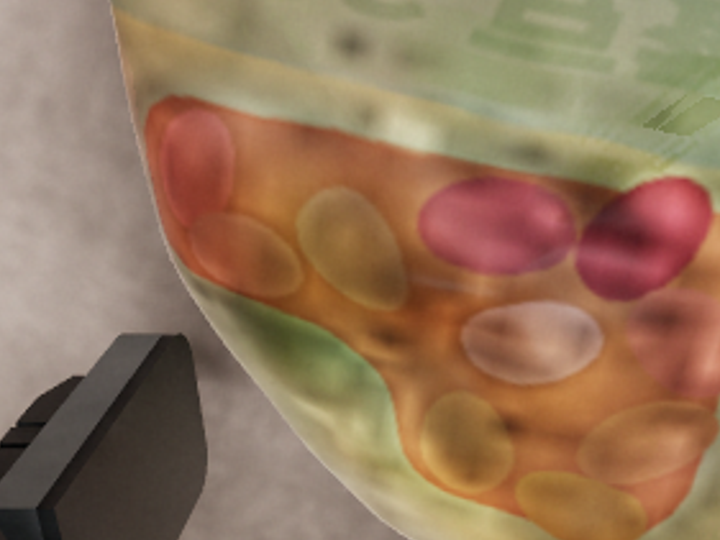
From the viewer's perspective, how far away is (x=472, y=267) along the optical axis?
0.363 ft

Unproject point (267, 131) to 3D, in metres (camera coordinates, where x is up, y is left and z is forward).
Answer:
(0.014, 0.009, 0.114)

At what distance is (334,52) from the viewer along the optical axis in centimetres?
11.2

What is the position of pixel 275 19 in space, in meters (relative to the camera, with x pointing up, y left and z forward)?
(0.026, 0.008, 0.113)

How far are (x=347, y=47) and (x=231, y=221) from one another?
23 millimetres

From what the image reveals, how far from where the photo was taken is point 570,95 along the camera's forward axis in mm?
109

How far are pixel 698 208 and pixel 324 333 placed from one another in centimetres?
4.4

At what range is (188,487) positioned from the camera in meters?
0.131

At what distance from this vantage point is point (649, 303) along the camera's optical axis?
0.110m

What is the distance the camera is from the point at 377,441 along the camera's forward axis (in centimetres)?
12.8

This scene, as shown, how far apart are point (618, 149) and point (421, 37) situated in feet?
0.078

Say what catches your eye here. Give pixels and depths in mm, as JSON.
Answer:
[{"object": "green snack bag", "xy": [570, 190], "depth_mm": 108}]

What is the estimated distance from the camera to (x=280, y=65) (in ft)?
0.371

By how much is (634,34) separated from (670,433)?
0.047m

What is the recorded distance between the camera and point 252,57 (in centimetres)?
11.4
